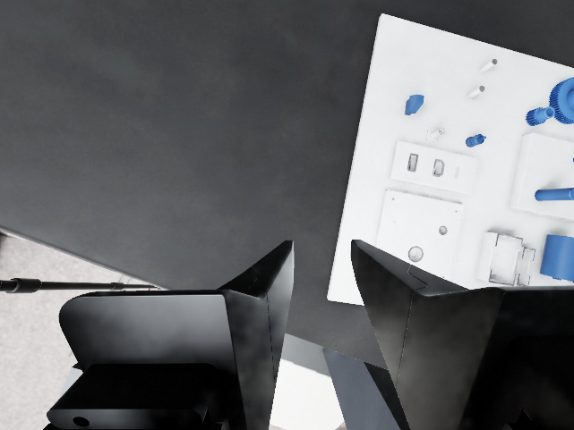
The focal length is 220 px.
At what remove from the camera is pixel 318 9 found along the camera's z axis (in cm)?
27.9

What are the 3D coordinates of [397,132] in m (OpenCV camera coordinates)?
(0.150, -0.110, 0.282)

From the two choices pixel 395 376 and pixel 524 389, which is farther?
pixel 395 376

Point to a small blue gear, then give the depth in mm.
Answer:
[537,119], 276 mm

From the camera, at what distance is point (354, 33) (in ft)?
0.924

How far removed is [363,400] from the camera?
488 mm

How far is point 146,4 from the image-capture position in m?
0.273

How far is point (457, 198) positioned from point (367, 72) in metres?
0.210

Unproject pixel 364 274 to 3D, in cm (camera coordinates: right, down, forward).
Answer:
(3.2, 2.4, 8.7)

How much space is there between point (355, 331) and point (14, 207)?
1.466 feet

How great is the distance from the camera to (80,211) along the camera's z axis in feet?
0.923

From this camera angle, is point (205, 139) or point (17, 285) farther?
point (17, 285)

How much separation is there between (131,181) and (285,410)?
0.915 metres

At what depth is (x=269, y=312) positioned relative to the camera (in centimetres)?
6.1

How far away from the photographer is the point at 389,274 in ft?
0.218

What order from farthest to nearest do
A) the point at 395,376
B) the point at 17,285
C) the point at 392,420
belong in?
the point at 17,285, the point at 392,420, the point at 395,376

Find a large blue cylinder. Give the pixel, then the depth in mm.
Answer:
[552,263], 276 mm

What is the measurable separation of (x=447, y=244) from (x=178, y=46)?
42.8 cm

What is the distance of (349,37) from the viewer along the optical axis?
28.2cm
